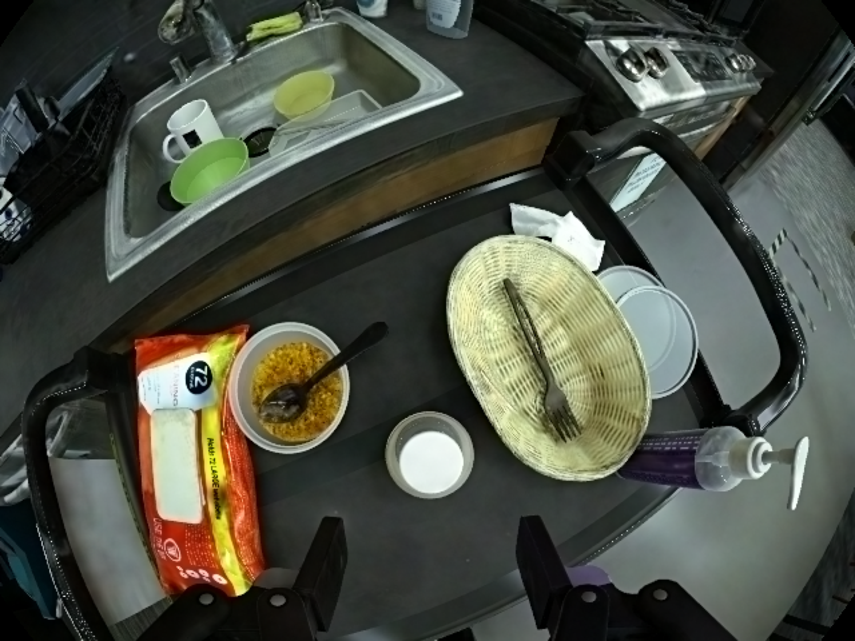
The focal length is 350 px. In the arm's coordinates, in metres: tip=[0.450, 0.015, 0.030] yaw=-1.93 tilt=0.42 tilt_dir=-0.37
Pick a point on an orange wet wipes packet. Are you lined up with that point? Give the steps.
Orange wet wipes packet: at (217, 541)
Going straight down, the gripper lands at: (429, 492)
Offset right in the image: about -0.189 m
Offset up in the image: about -0.078 m
Image right, in the arm's axes = (cos(yaw), sin(yaw)) = (cos(-1.93), sin(-1.93)) = (-0.352, -0.936)
Image up, in the arm's axes = (-sin(yaw), cos(yaw)) = (0.936, -0.352)
Move = offset right * image right + offset up * image up = -0.189 * (-0.352, -0.936) + (-0.078) * (0.936, -0.352) = (-0.006, 0.204) m
Target = tip + move = (0.450, 0.015) + (-0.006, 0.204) = (0.444, 0.219) m
Distance to move = sqrt((-0.006)^2 + 0.204^2) = 0.204 m
Lined up (within 0.02 m)? 0.204 >= 0.02, so no
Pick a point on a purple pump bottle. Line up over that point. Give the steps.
Purple pump bottle: at (673, 453)
Going straight down, the gripper lands at: (429, 492)
Offset right in the image: about 0.184 m
Offset up in the image: about 0.008 m
Image right, in the arm's axes = (cos(yaw), sin(yaw)) = (cos(-1.93), sin(-1.93)) = (-0.352, -0.936)
Image up, in the arm's axes = (-sin(yaw), cos(yaw)) = (0.936, -0.352)
Move = offset right * image right + offset up * image up = 0.184 * (-0.352, -0.936) + 0.008 * (0.936, -0.352) = (-0.057, -0.175) m
Target = tip + move = (0.450, 0.015) + (-0.057, -0.175) = (0.393, -0.160) m
Distance to move = sqrt((-0.057)^2 + (-0.175)^2) = 0.184 m
Lined up before the move (within 0.02 m)? 0.184 >= 0.02, so no
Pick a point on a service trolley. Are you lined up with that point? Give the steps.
Service trolley: at (759, 415)
Going straight down, the gripper lands at: (429, 492)
Offset right in the image: about 0.347 m
Offset up in the image: about 0.019 m
Image right, in the arm's axes = (cos(yaw), sin(yaw)) = (cos(-1.93), sin(-1.93)) = (-0.352, -0.936)
Image up, in the arm's axes = (-sin(yaw), cos(yaw)) = (0.936, -0.352)
Move = offset right * image right + offset up * image up = 0.347 * (-0.352, -0.936) + 0.019 * (0.936, -0.352) = (-0.104, -0.331) m
Target = tip + move = (0.450, 0.015) + (-0.104, -0.331) = (0.346, -0.316) m
Distance to move = sqrt((-0.104)^2 + (-0.331)^2) = 0.347 m
Lined up (within 0.02 m)? 0.347 >= 0.02, so no
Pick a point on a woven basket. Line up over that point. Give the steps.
Woven basket: at (576, 309)
Going straight down, the gripper lands at: (429, 492)
Offset right in the image: about 0.145 m
Offset up in the image: about 0.151 m
Image right, in the arm's axes = (cos(yaw), sin(yaw)) = (cos(-1.93), sin(-1.93)) = (-0.352, -0.936)
Image up, in the arm's axes = (-sin(yaw), cos(yaw)) = (0.936, -0.352)
Move = offset right * image right + offset up * image up = 0.145 * (-0.352, -0.936) + 0.151 * (0.936, -0.352) = (0.090, -0.189) m
Target = tip + move = (0.450, 0.015) + (0.090, -0.189) = (0.540, -0.174) m
Distance to move = sqrt(0.090^2 + (-0.189)^2) = 0.209 m
Lined up before the move (within 0.02 m)? 0.209 >= 0.02, so no
